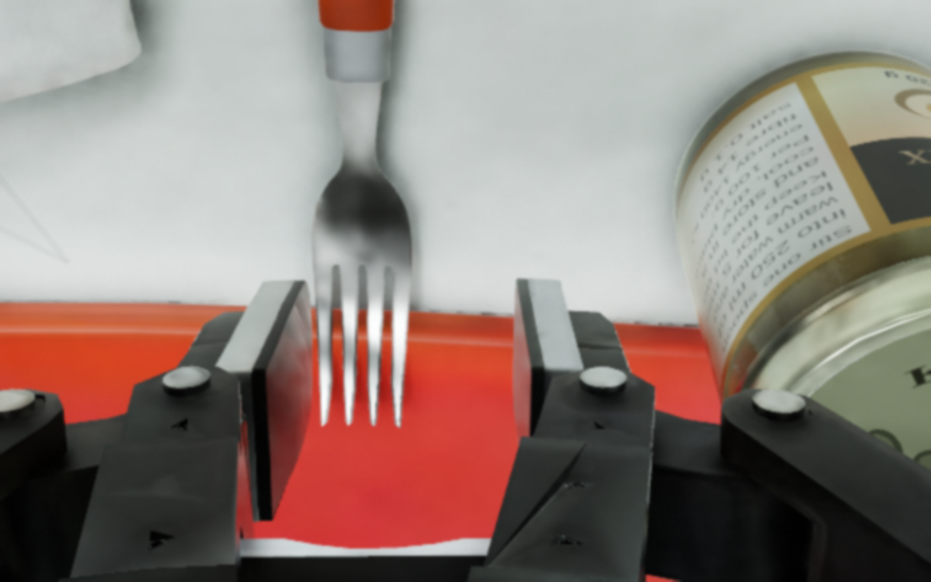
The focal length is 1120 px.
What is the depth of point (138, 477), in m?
0.097
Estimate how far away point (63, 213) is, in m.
0.272
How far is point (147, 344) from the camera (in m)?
0.283
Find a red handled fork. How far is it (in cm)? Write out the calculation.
Position in the image: (348, 227)
Endpoints: (314, 213), (406, 213)
Size in the image = 406 - 314 = 92 px
Actual size ≈ 2.2 cm
Depth = focal length · actual size / size in the image = 1120 · 2.2 / 92 = 26.8 cm
